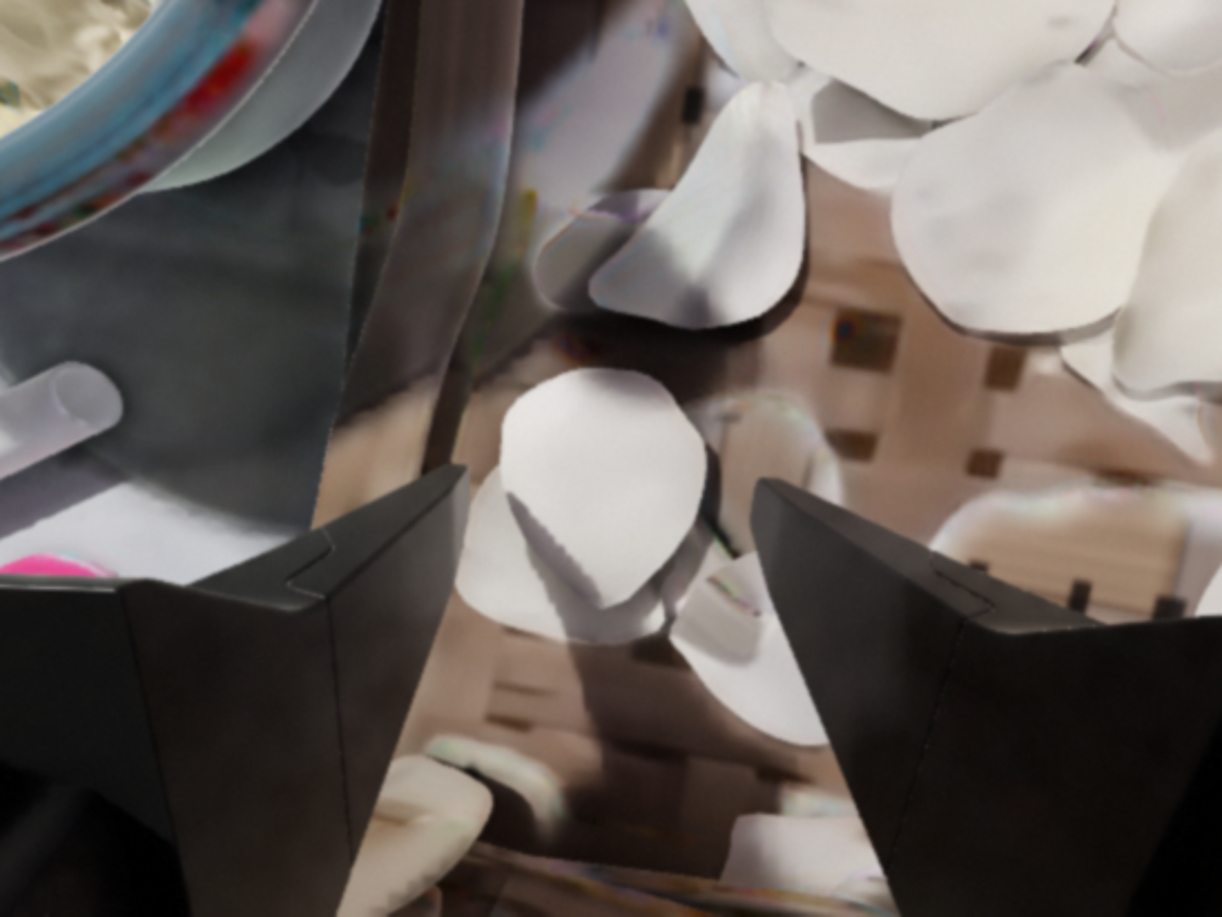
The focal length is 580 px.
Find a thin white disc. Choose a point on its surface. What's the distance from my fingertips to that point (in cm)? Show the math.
Where the fingertips would meet: pixel (612, 499), depth ≈ 11.0 cm
Thin white disc: pixel (632, 505), depth ≈ 11.8 cm
Forward = object depth − fingertip depth = 11.8 − 11.0 = 0.8 cm
Right of the fingertips ≈ 0.4 cm
Down from the fingertips ≈ 0.3 cm
Distance = √(forward² + right² + down²) = √(0.8² + 0.4² + 0.3²) = 0.9 cm
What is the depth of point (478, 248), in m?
0.122
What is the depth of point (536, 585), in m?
0.128
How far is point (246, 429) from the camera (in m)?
0.167
